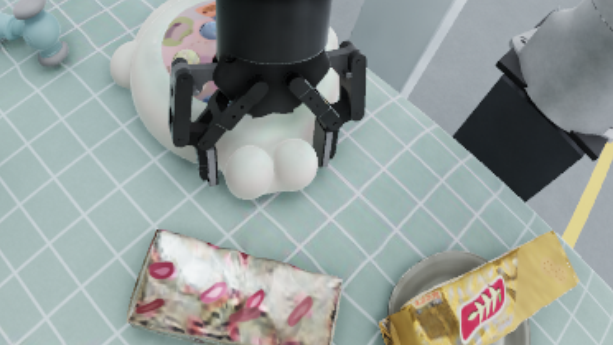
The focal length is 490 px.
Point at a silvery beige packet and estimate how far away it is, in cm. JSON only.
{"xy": [226, 309], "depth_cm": 34.8}
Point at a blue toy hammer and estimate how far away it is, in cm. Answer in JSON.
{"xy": [48, 28], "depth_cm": 38.7}
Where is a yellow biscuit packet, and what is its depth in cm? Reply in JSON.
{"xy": [516, 283], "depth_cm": 37.2}
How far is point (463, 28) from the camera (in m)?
1.57
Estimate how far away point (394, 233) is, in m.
0.43
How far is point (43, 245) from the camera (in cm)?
36.7
